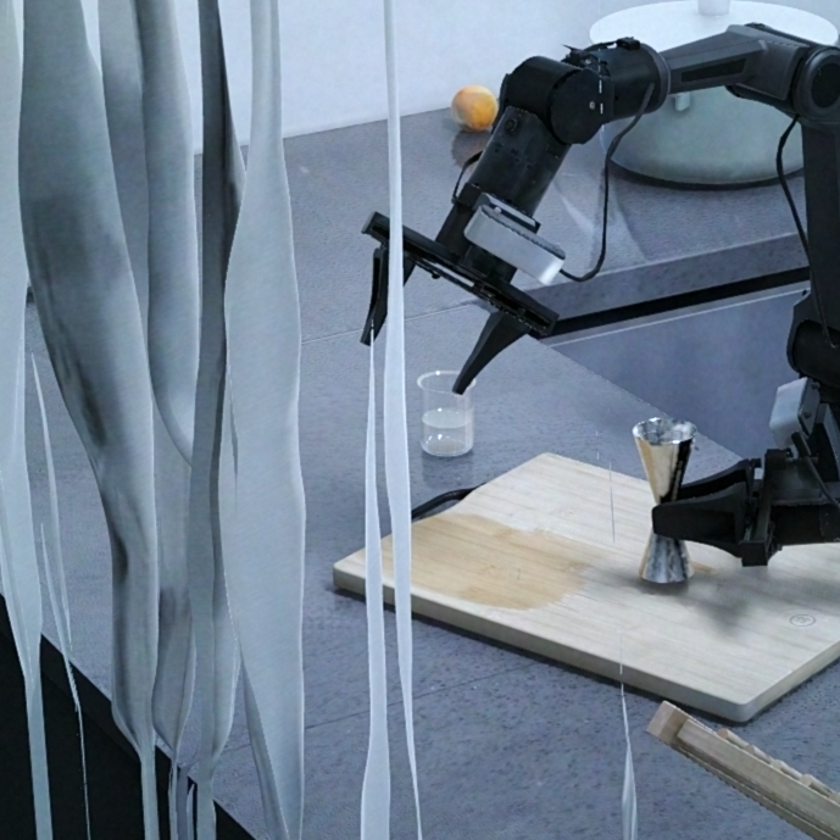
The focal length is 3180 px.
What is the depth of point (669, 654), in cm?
225.8
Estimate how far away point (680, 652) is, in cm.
225.9
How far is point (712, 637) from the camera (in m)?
2.282
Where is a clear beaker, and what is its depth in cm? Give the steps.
Position in the image: (450, 411)
Opposite edges: (446, 370), (446, 455)
Size in the image = 455 - 370 = 85 px
Actual size ≈ 7.3 cm
Depth = focal length · actual size / size in the image = 3180 · 7.3 / 85 = 273.1 cm
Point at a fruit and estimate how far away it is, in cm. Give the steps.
Position in the image: (474, 101)
Opposite edges: (451, 108), (497, 108)
Size in the image = 497 - 451 = 46 px
Actual size ≈ 5.0 cm
Depth = focal length · actual size / size in the image = 3180 · 5.0 / 46 = 345.7 cm
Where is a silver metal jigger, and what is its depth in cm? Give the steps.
Position in the image: (658, 443)
Opposite edges: (661, 418), (681, 484)
Size in the image = √((681 - 661)² + (484 - 418)²) = 69 px
Actual size ≈ 5.2 cm
Depth = focal length · actual size / size in the image = 3180 · 5.2 / 69 = 239.7 cm
